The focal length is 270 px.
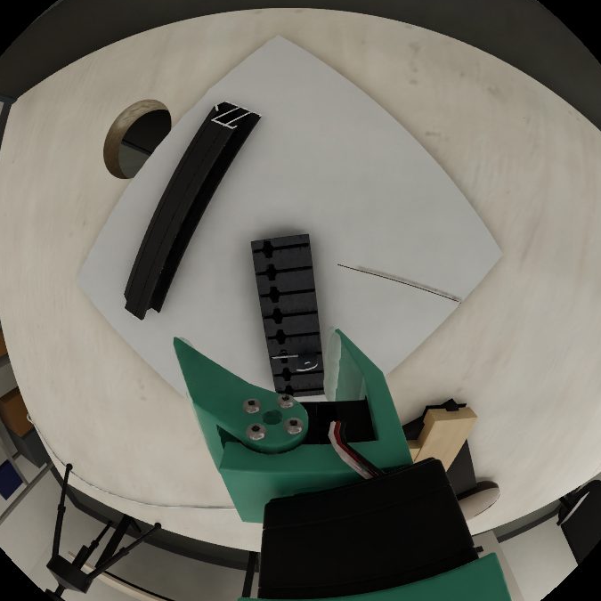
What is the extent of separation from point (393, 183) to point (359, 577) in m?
0.20

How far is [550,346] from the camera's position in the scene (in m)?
0.21

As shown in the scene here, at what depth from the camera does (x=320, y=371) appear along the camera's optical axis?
0.614 ft

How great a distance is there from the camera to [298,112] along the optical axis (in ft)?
0.52

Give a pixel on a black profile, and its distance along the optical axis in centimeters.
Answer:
(211, 156), 14.4 centimeters

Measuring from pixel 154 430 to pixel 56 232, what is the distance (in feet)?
0.83

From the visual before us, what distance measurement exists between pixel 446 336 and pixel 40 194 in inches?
18.32

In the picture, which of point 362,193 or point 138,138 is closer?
point 362,193

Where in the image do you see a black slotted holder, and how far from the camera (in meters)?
(292, 302), 0.174 meters

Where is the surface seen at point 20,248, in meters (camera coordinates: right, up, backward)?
(-0.368, 0.069, -0.203)

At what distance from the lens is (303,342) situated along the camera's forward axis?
18.0 cm

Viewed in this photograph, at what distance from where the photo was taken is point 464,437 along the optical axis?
0.21 meters

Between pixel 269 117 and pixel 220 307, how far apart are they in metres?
0.15

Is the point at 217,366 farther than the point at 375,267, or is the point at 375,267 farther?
the point at 375,267

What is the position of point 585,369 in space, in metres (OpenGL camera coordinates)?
(0.419, -0.099, -0.217)

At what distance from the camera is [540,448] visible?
0.25 meters

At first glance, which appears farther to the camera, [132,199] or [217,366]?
[132,199]

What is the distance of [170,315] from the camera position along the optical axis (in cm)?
19.8

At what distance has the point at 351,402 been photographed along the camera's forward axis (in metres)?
0.08
